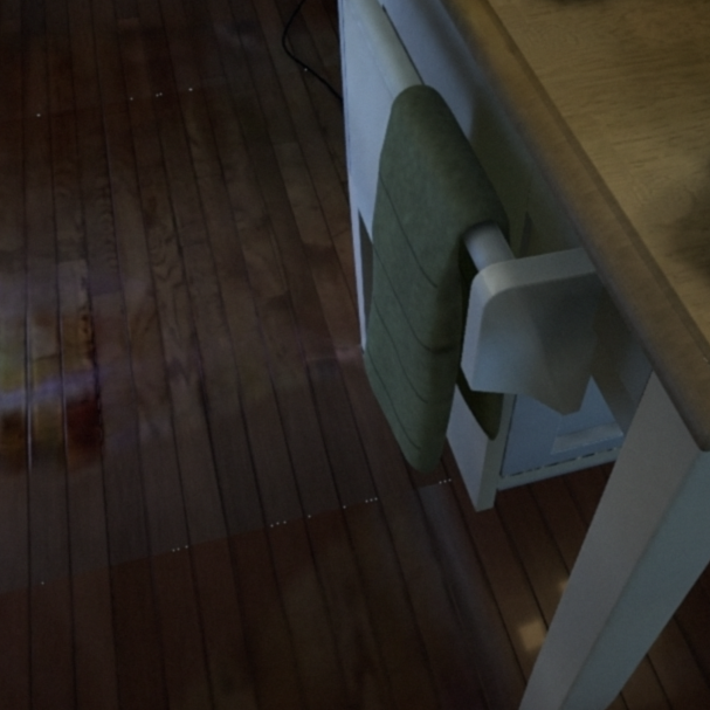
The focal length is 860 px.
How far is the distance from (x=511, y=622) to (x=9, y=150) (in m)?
1.440

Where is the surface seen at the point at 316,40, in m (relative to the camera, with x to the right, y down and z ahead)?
(-0.094, -0.771, 2.103)

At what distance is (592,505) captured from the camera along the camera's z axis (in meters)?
1.299

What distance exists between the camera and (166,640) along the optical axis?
3.968 ft

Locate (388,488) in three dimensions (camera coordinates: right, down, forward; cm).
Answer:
(5.3, 20.7, 133.6)

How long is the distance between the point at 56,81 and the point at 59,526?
3.867 feet

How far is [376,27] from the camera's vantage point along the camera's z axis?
65.6 cm

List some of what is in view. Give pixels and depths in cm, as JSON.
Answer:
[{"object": "green cloth", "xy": [438, 190], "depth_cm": 53.9}]

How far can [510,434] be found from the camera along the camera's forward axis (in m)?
0.791

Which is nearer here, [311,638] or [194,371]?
[311,638]

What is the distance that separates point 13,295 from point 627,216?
4.745 ft

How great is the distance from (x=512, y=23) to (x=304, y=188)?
1299 millimetres

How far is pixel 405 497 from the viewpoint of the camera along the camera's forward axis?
1.325m

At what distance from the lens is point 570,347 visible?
50.7 cm

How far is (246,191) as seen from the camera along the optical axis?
1.774m

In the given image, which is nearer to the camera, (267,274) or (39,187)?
(267,274)

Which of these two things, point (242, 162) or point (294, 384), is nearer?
point (294, 384)

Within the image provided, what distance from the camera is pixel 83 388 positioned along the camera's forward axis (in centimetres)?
148.3
